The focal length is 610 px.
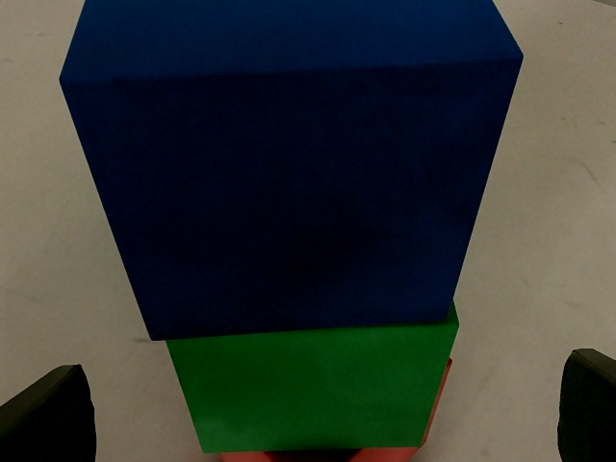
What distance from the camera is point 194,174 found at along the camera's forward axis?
74 mm

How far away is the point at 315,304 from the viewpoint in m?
0.096

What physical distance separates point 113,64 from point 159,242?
0.026 m

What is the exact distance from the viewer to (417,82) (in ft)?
0.219

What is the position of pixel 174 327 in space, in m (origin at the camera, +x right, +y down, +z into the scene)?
(-0.021, 0.015, 0.098)

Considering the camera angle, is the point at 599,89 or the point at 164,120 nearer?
the point at 164,120

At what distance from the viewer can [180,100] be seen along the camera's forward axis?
0.066 metres

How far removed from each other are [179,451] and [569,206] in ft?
0.604

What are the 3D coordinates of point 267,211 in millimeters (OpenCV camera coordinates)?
(-5, -3, 80)

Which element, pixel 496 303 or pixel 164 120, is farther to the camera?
pixel 496 303

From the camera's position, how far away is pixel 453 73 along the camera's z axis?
66mm

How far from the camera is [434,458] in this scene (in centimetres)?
18.7

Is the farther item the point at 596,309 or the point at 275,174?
the point at 596,309

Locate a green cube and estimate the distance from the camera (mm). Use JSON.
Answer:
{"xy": [342, 411], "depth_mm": 124}

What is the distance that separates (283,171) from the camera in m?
0.075

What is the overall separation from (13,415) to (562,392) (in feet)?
0.313

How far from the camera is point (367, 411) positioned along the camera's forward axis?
0.124 meters

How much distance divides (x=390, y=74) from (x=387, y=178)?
15 mm
